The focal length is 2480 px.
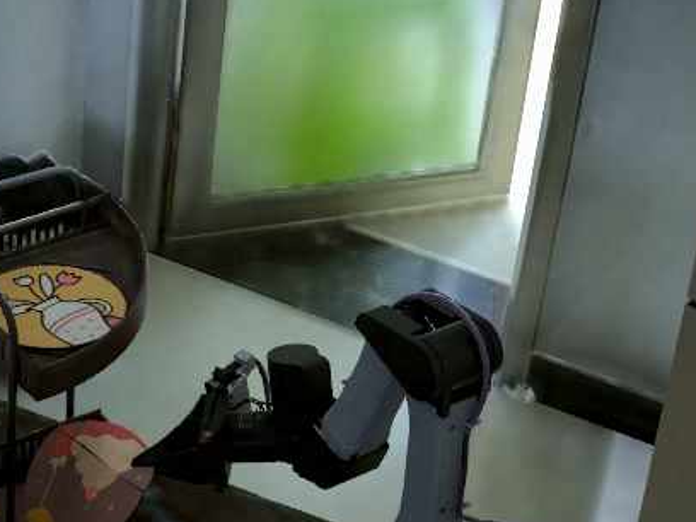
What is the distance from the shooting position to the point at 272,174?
4605 mm

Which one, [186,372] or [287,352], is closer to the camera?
[287,352]

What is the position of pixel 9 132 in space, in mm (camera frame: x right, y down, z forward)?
(-576, -219, 4226)

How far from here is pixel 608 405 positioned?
13.876ft

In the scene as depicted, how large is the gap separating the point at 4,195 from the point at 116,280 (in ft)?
5.19

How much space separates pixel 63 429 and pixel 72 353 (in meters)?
0.29

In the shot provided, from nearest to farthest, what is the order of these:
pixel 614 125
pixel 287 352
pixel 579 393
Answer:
1. pixel 287 352
2. pixel 614 125
3. pixel 579 393

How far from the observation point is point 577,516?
4.05 metres

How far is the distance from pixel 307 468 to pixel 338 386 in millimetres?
1618

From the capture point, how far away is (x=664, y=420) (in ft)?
11.08

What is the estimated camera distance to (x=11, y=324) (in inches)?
97.09

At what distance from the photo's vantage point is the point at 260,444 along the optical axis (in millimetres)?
2714

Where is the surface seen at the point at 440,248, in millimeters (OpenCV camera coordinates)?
(174, -24, 4664)

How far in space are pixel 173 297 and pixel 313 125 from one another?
0.42 meters

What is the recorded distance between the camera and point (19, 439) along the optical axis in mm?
2834

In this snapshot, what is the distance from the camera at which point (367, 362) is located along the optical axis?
8.380 feet

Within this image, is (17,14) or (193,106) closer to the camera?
(17,14)
